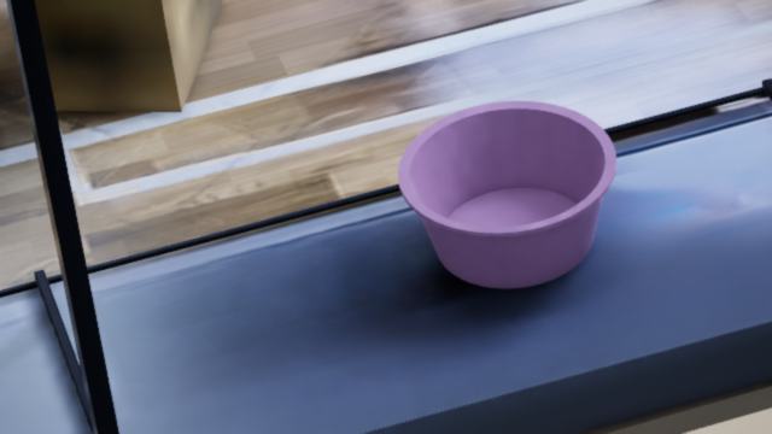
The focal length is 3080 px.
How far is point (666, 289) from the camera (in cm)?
432.3
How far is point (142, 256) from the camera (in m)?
4.516
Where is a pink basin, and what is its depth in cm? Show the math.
Position in the image: (473, 183)
Opposite edges: (402, 194), (604, 194)
Size in pixels = 604 - 402 = 202 px
True size ≈ 28.6 cm
Depth = focal length * true size / size in pixels = 3080 * 28.6 / 202 = 436.1 cm
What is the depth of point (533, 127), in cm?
450.2
